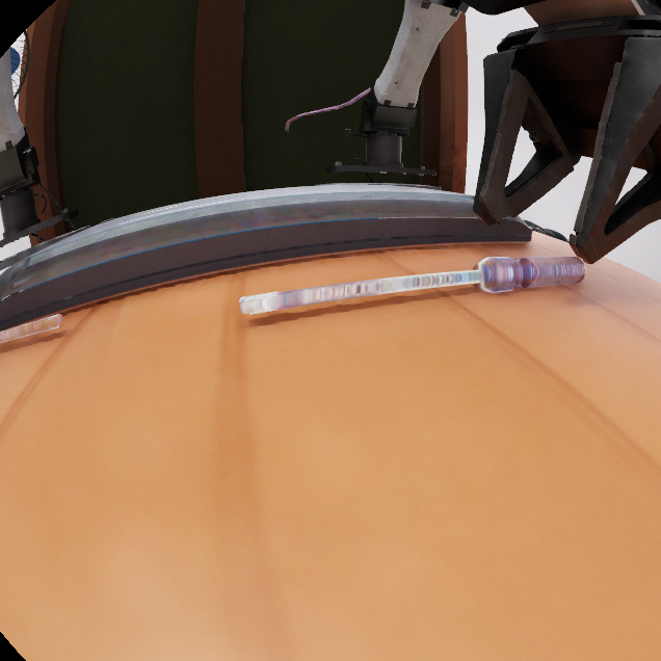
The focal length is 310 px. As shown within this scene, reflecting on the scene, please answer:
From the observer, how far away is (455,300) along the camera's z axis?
0.08 metres

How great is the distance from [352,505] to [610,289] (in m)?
0.14

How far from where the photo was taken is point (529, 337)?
0.210 ft

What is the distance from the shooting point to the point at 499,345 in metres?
0.06

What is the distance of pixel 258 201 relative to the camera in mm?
132

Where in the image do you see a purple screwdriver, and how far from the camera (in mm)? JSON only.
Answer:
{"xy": [511, 276], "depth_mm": 85}

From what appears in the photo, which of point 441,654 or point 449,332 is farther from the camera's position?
point 449,332

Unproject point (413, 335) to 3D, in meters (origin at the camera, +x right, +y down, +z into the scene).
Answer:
(0.018, 0.001, 0.067)

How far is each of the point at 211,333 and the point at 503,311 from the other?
0.250 ft

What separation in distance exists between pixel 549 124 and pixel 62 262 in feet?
0.68

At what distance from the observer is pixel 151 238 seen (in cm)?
10.2

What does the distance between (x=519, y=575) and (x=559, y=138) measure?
16.0cm

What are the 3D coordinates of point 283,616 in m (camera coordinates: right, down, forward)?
(-0.005, 0.027, 0.021)

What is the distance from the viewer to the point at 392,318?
0.245ft

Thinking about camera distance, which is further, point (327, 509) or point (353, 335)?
point (353, 335)

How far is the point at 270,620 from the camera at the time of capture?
0.02 m

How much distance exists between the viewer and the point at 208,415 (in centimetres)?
4.7

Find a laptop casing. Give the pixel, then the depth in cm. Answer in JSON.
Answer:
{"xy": [338, 207], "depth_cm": 12.4}

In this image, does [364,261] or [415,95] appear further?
[415,95]
